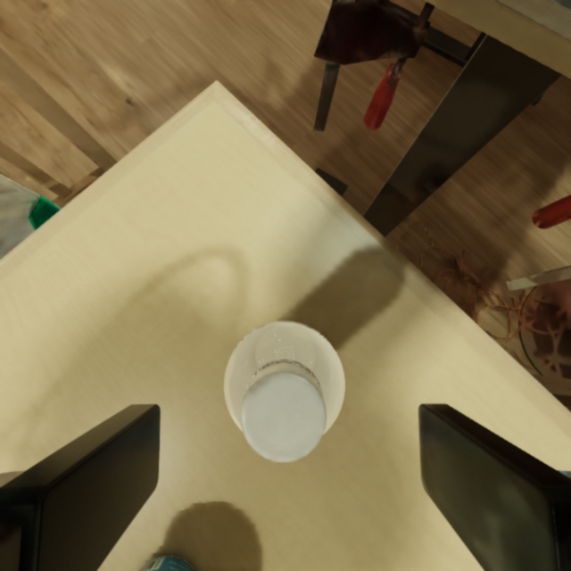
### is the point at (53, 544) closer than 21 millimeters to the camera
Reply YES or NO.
NO.

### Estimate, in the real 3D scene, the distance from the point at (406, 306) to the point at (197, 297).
~232 millimeters.

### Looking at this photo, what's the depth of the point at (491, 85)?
~340 millimeters.

